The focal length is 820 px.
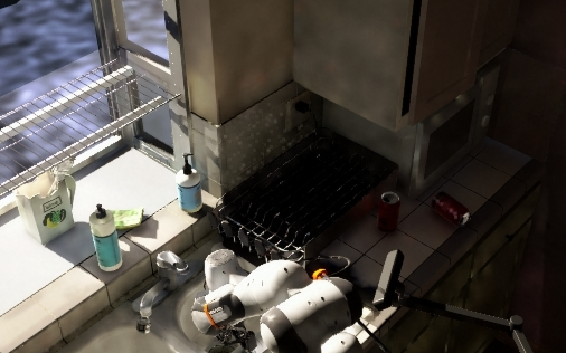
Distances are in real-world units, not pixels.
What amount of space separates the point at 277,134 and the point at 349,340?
1054 mm

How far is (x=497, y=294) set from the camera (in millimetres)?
2982

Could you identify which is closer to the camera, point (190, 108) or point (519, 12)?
point (190, 108)

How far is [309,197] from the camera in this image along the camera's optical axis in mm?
2607

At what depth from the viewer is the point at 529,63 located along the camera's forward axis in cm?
259.6

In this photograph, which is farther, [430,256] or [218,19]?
[430,256]

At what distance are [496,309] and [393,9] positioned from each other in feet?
4.790

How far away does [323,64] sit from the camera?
7.713 feet

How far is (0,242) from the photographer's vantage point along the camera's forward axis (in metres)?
2.339

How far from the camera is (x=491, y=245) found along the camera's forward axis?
263.4 centimetres

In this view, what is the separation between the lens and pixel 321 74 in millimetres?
2378

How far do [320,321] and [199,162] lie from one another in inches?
37.44

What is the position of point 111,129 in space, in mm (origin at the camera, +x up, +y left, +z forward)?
(125, 452, 2221)

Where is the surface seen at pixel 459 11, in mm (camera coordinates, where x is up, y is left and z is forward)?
(435, -464, 2155)

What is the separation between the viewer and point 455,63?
227.4cm

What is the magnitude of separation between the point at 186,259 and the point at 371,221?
57.7cm

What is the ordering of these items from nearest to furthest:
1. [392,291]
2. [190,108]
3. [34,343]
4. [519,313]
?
1. [392,291]
2. [34,343]
3. [190,108]
4. [519,313]
